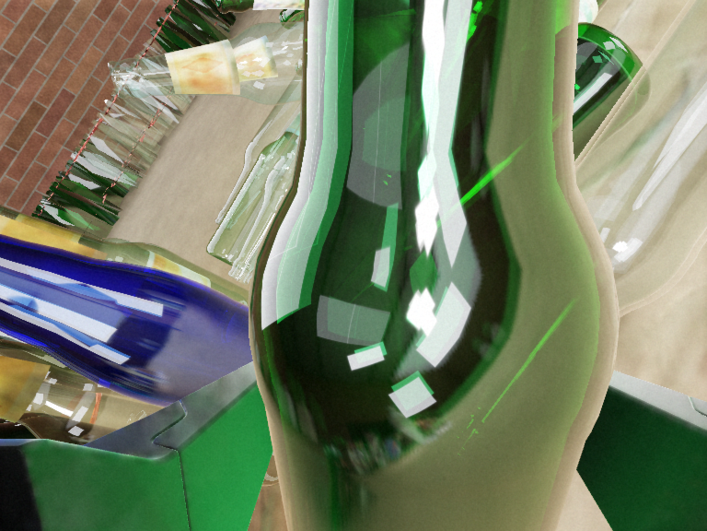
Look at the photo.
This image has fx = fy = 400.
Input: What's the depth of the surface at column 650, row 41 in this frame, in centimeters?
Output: 25.5
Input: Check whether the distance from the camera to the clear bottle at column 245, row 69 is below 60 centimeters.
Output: yep
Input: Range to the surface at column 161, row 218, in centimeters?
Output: 109.0
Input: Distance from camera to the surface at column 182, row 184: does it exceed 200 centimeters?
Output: nope
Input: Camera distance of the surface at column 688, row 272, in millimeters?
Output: 185
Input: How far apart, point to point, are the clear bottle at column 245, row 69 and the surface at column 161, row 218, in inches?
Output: 34.9
